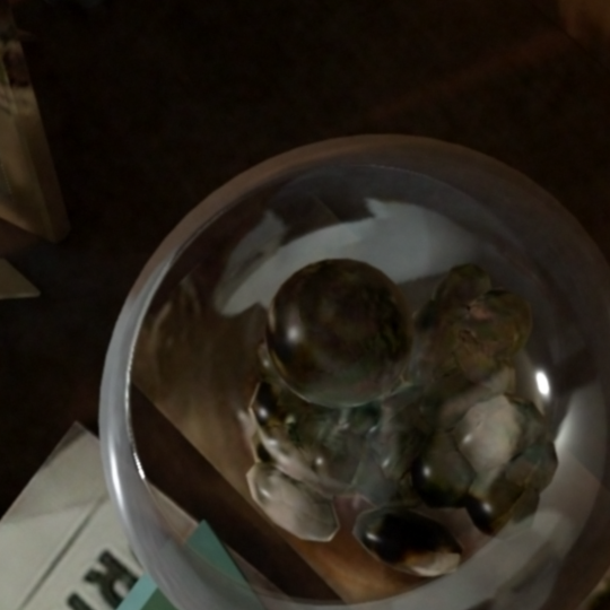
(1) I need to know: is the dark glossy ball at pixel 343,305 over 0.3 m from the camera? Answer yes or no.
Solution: no
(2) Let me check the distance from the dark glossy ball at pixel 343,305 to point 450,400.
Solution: 0.055 m
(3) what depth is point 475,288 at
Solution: 0.262 m
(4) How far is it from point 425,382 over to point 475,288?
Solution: 0.038 m
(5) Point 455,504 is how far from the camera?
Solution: 0.250 m
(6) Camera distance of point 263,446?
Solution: 0.271 m
